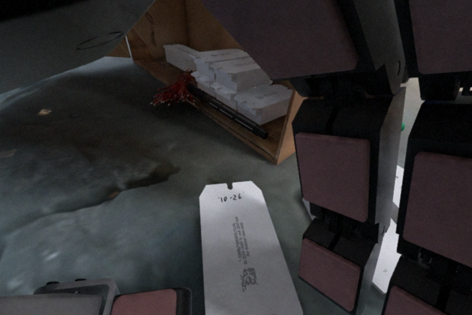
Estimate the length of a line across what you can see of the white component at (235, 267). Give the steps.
Actual span ≈ 3.9 cm
Opposite edges: (202, 269), (286, 264)
Span in the image = √((286 − 202)² + (269 − 264)²) = 84 px
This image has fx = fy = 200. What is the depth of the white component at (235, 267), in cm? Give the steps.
Distance = focal length × actual span / span in the image = 200 × 3.9 / 84 = 9.3 cm
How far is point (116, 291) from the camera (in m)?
0.076
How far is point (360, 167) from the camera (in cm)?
5.8
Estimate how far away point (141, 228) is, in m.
0.127
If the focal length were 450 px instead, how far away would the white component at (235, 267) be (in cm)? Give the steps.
Distance = focal length × actual span / span in the image = 450 × 3.9 / 84 = 20.9 cm
